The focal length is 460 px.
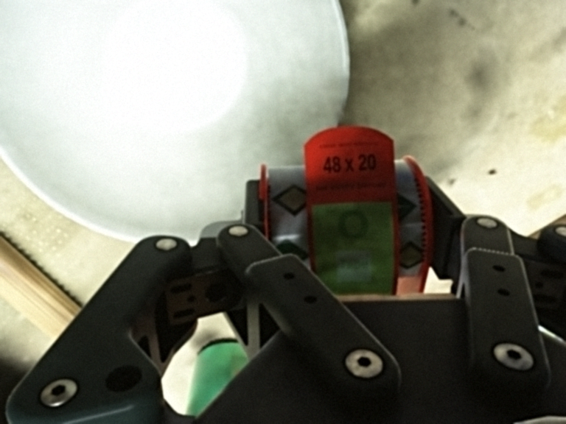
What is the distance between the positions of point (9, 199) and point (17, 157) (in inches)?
2.74

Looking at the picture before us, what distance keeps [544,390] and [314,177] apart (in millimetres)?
77

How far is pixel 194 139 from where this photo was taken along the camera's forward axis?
0.743 feet

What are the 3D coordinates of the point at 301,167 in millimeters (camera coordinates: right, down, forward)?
(6, -16, 161)

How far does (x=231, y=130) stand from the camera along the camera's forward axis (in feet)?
0.74

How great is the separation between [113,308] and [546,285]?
110 millimetres

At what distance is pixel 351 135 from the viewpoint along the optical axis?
132mm

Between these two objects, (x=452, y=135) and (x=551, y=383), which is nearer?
(x=551, y=383)

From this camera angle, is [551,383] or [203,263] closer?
[551,383]

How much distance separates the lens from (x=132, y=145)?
0.22m

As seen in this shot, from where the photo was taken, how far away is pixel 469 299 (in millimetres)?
92

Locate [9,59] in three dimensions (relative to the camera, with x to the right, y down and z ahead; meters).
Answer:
(-0.109, -0.060, 0.183)

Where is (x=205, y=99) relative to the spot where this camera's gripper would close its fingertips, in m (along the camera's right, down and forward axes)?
(-0.056, -0.048, 0.046)

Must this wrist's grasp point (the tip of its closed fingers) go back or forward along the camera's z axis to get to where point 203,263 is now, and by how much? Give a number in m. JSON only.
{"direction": "back", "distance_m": 0.055}

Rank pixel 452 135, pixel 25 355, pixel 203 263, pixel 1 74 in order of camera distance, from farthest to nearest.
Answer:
pixel 25 355
pixel 452 135
pixel 1 74
pixel 203 263

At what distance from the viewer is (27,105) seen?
19.3cm

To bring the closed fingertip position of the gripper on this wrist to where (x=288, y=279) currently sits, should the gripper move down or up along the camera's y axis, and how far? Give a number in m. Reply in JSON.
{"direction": "down", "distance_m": 0.020}

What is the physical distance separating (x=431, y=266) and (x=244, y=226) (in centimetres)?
6.6

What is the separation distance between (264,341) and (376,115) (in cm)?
16.2

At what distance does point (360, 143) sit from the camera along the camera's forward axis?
5.18 inches

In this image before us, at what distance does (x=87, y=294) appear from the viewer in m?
0.27

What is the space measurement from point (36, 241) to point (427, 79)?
0.23 m

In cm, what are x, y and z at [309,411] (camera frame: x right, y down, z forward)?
(0.4, 3.2, 7.4)

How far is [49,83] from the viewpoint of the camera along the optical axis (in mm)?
199

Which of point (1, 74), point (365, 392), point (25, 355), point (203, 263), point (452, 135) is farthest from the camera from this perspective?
point (25, 355)

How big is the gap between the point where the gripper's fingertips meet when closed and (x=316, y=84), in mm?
54

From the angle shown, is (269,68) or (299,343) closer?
(299,343)
